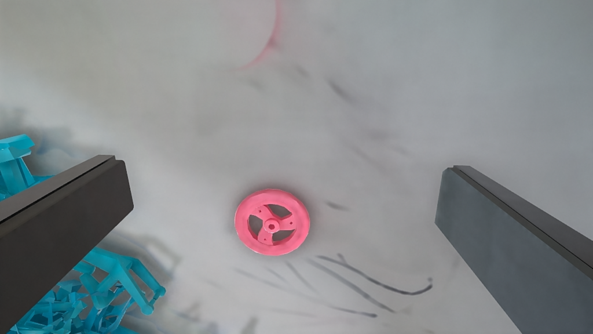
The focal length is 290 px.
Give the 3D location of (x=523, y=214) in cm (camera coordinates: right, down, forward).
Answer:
(4.1, 0.8, 5.2)

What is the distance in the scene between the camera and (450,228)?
69mm

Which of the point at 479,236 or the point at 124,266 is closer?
the point at 479,236

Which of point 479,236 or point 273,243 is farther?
point 273,243

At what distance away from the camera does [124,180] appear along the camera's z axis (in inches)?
2.84

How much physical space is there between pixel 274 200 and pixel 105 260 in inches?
2.92

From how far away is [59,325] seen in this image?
0.356 feet

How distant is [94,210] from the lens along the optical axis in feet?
0.20

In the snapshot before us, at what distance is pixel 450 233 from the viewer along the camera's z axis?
0.07m

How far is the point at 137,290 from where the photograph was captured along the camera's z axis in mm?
116

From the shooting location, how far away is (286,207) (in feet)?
0.37

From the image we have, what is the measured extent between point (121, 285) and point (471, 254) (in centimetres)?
14.1

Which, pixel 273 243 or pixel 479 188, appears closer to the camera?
pixel 479 188

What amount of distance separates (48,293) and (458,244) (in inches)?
5.64

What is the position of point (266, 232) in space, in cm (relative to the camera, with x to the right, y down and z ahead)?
(-1.2, 2.7, 11.8)

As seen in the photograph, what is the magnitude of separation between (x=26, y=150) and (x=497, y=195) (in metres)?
0.14

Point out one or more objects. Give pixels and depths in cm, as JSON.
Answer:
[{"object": "pink wheel", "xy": [263, 246], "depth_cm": 12.0}]

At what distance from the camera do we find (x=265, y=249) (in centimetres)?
12.0
